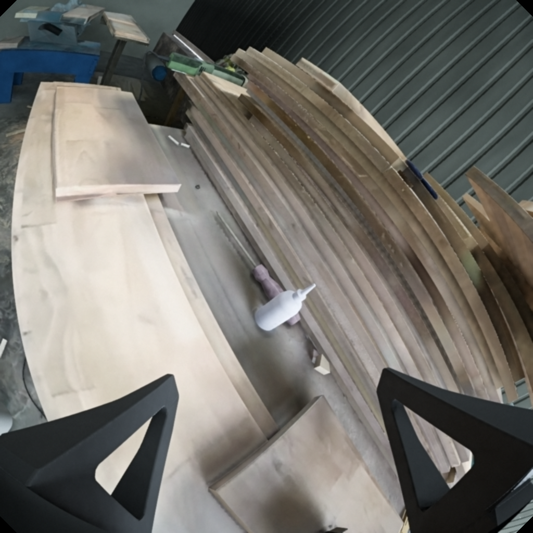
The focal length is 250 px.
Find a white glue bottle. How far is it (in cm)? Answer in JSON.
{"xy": [270, 311], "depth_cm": 36.0}
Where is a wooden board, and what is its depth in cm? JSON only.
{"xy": [506, 219], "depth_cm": 16.4}
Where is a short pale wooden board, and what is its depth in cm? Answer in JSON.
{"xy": [121, 161], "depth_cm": 32.1}
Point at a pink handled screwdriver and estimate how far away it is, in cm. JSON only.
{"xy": [270, 286], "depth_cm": 41.8}
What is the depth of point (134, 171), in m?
0.327
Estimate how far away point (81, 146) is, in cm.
28.3
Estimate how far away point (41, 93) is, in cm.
28.8
